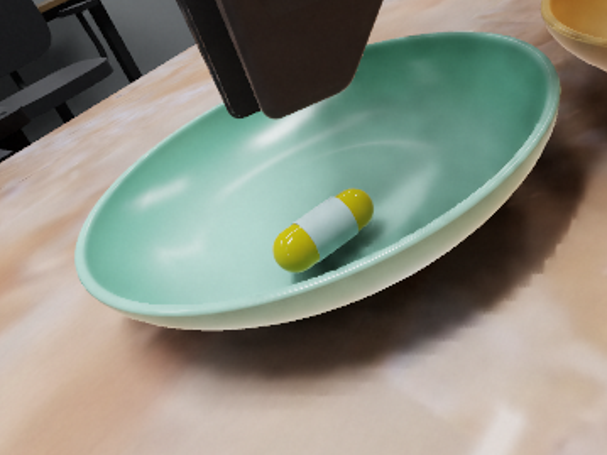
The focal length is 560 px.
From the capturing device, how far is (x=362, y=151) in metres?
0.14

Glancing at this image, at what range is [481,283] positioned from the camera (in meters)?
0.09

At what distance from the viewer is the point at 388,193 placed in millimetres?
117

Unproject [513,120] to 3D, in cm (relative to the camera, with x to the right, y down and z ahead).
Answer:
(4.1, -2.1, 10.7)

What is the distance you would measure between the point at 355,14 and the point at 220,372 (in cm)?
6.2

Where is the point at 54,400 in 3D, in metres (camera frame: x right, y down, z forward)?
(-0.046, 0.032, 0.109)

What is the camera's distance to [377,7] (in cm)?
7.0

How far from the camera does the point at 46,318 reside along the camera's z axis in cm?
13.6

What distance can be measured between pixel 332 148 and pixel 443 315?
0.07 m

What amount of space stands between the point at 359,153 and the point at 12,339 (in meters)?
0.09

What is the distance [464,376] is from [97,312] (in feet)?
0.28

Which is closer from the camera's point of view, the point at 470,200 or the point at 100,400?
the point at 470,200

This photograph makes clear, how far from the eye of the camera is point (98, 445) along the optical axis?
94 millimetres

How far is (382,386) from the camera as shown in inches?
3.19

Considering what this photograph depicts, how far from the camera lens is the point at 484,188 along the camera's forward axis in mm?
76
